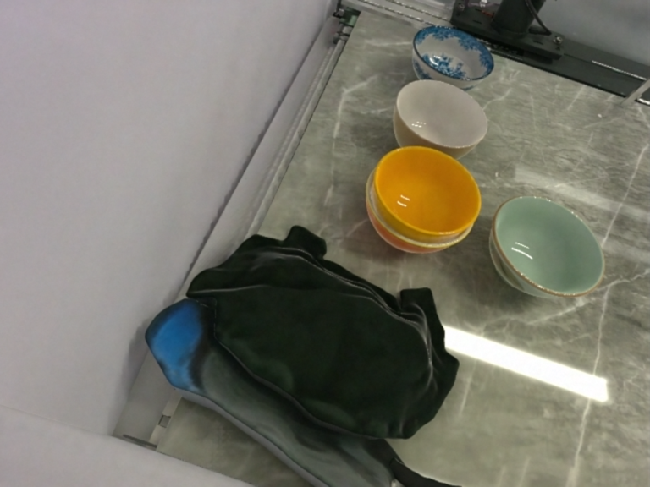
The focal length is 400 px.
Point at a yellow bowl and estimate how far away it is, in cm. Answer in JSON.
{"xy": [427, 212], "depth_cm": 45.3}
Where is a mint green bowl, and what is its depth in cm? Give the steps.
Position in the image: (548, 259)
Endpoints: (489, 236), (604, 259)
Apparent size = sqrt((604 - 489)^2 + (259 - 236)^2) = 117 px
True size: about 12.1 cm
Depth = focal length * true size / apparent size = 400 * 12.1 / 117 = 41.4 cm
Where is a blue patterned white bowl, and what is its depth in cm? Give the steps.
Position in the image: (442, 45)
Endpoints: (413, 47), (493, 68)
Apparent size = sqrt((493 - 413)^2 + (68 - 47)^2) = 83 px
True size: about 11.7 cm
Depth = focal length * true size / apparent size = 400 * 11.7 / 83 = 56.4 cm
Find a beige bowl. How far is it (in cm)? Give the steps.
Position in the image: (446, 120)
Endpoints: (394, 108), (487, 129)
Apparent size = sqrt((487 - 394)^2 + (129 - 108)^2) = 95 px
True size: about 11.7 cm
Depth = focal length * true size / apparent size = 400 * 11.7 / 95 = 49.3 cm
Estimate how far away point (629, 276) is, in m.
0.490
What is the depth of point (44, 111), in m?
0.154
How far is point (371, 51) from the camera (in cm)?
63.5
